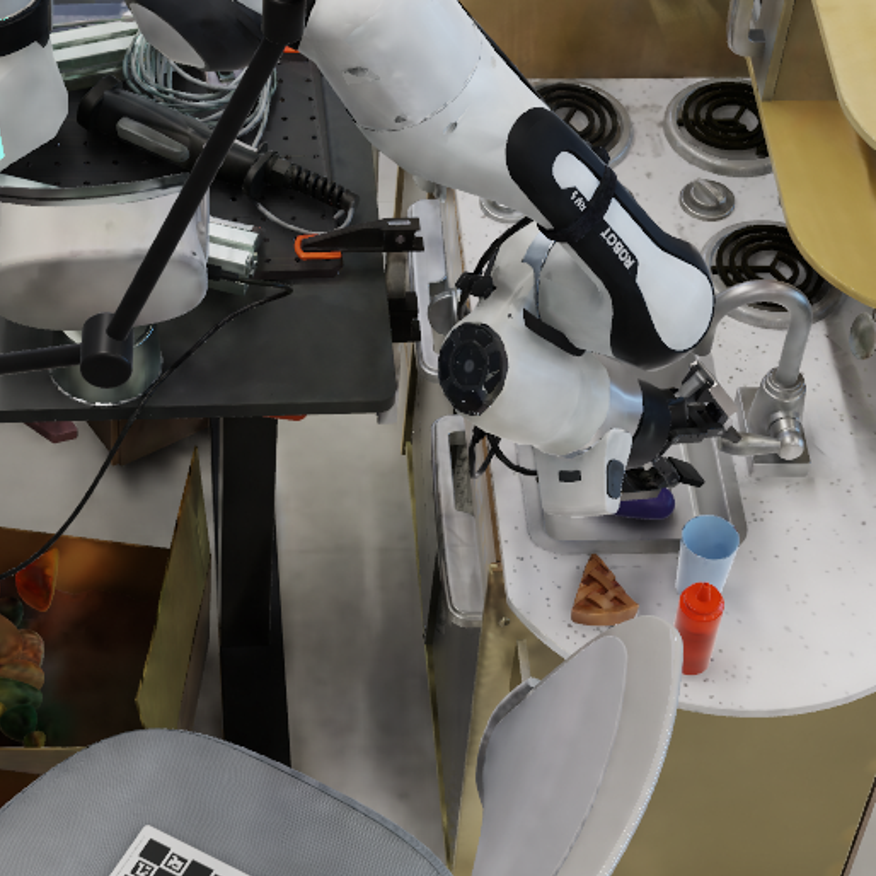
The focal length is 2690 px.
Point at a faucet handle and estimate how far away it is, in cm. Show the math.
Location: (752, 443)
Opposite edges: (729, 453), (800, 435)
Span in pixels = sqrt((800 - 729)**2 + (453 - 435)**2) = 73 px
True span ~ 6.4 cm
Depth = focal length * true span / span in pixels = 2690 * 6.4 / 73 = 235.8 cm
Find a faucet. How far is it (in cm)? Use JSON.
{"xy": [733, 295], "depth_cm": 221.3}
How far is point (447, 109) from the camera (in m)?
1.87
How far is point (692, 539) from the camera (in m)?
2.23
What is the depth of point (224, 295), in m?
2.27
